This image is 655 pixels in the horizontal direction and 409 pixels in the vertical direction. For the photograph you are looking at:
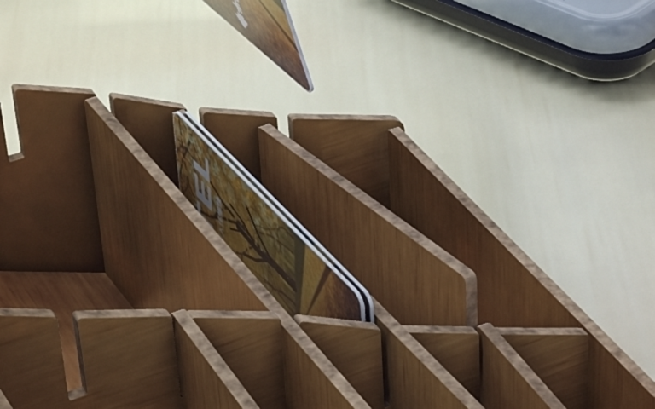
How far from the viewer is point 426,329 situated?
51.7 cm

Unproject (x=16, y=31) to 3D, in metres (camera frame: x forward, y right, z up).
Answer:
(0.792, -0.101, 0.056)

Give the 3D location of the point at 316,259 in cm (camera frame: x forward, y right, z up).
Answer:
(52.1, -0.2, -1.2)

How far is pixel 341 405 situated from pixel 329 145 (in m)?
0.14

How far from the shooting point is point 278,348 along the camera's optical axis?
1.636 ft

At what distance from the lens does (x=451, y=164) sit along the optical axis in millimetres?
716

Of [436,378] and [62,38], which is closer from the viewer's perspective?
[436,378]

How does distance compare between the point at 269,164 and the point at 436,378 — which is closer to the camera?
the point at 436,378

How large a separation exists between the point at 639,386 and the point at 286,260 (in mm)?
81

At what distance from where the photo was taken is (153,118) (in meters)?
0.58

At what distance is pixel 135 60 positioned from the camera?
0.77 metres

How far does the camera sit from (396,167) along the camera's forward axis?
24.10 inches

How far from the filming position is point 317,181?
57.2 cm

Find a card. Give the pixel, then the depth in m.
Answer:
(275, 24), 0.509 m

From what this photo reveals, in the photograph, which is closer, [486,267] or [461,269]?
[461,269]

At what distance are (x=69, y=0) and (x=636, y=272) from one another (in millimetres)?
236

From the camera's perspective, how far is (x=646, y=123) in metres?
0.73

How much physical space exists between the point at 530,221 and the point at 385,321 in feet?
0.61
